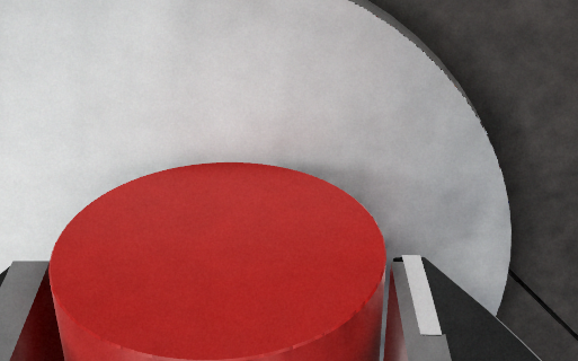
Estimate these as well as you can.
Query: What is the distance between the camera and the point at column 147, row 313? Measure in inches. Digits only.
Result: 5
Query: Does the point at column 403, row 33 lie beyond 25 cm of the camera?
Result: No.
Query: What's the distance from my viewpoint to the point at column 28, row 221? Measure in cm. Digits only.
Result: 16
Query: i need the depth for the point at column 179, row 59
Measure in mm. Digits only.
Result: 141
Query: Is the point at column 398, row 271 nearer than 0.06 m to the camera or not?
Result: No.
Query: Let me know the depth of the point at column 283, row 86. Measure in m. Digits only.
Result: 0.14
